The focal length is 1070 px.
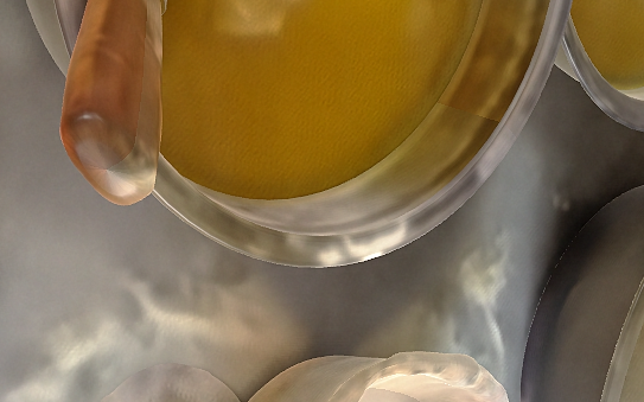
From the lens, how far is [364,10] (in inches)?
16.46

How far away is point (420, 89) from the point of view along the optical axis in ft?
1.463

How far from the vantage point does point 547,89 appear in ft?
1.927

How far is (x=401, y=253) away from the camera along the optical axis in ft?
1.784

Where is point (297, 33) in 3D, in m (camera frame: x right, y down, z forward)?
(-0.009, -0.062, 0.401)

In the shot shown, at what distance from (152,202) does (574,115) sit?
272 millimetres

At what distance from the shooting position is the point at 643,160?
65.7cm

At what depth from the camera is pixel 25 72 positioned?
40.2cm

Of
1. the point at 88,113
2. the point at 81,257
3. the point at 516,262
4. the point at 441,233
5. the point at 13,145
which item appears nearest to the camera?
the point at 88,113

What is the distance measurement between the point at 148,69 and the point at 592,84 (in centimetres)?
27.1

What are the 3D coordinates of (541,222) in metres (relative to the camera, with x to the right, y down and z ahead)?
(0.125, 0.012, 0.608)

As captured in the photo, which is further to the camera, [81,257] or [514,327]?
[514,327]

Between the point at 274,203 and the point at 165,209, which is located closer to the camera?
the point at 274,203

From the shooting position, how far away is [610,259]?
1.879ft

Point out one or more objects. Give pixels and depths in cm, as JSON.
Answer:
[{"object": "utensil", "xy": [116, 80], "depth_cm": 25.8}]

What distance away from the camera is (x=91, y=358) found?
44.4 cm

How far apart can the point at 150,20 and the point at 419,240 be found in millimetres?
272

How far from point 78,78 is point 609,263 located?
387 millimetres
